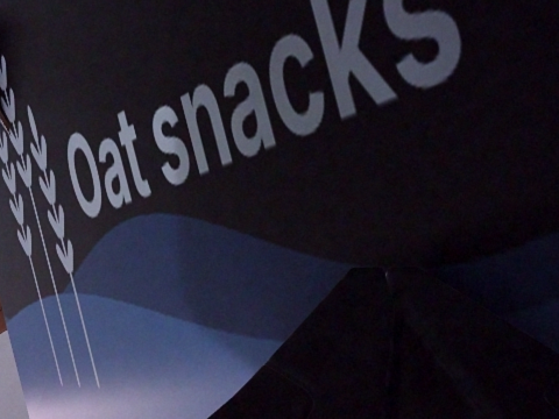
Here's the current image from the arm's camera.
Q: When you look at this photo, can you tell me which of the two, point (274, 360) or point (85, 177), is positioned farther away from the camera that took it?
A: point (85, 177)
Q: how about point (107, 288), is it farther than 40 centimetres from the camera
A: no
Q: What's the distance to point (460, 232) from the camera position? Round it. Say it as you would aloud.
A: ten centimetres
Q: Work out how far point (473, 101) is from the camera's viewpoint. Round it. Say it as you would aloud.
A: nine centimetres
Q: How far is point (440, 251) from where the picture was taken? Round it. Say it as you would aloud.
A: ten centimetres
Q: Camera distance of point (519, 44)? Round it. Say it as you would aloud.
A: nine centimetres
